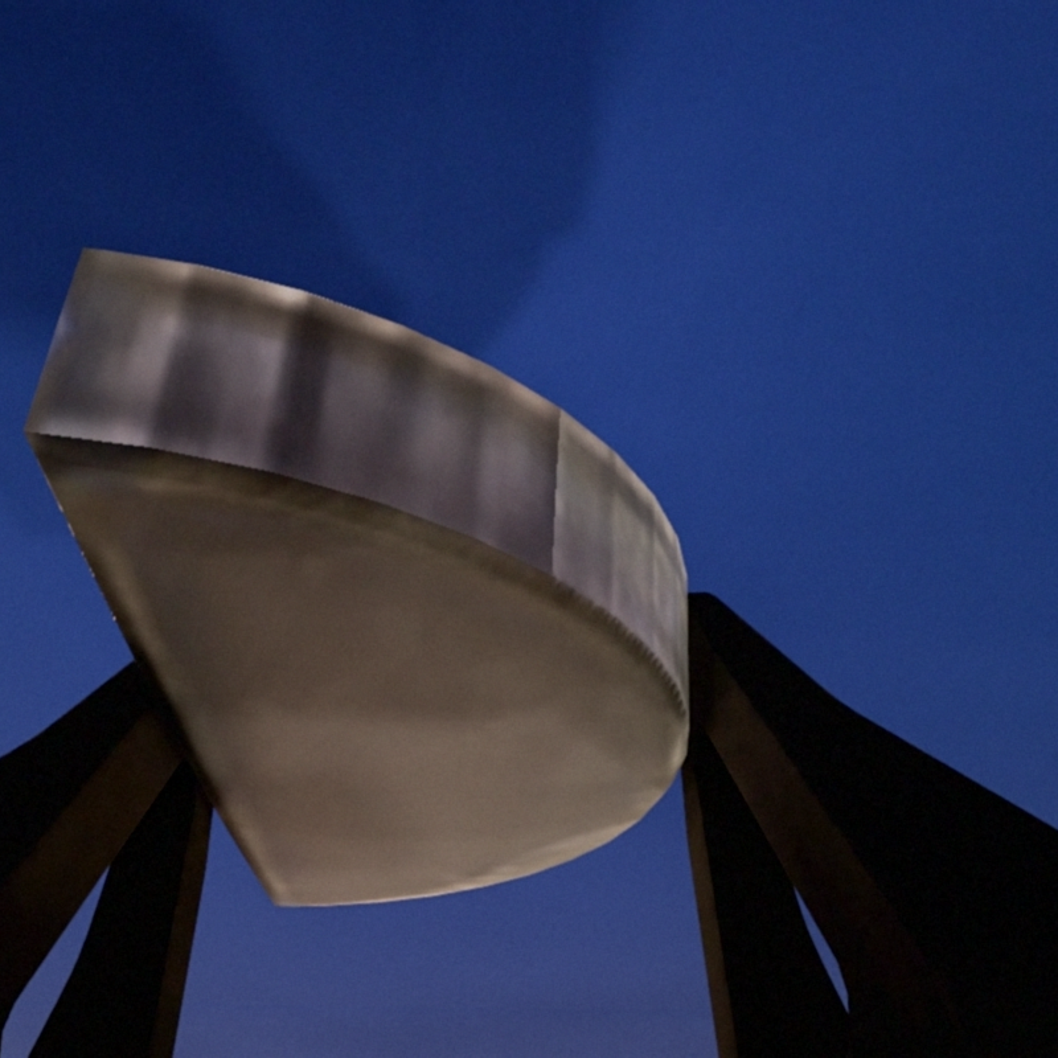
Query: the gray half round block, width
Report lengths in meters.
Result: About 0.041 m
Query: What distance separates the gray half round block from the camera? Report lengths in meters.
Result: About 0.114 m
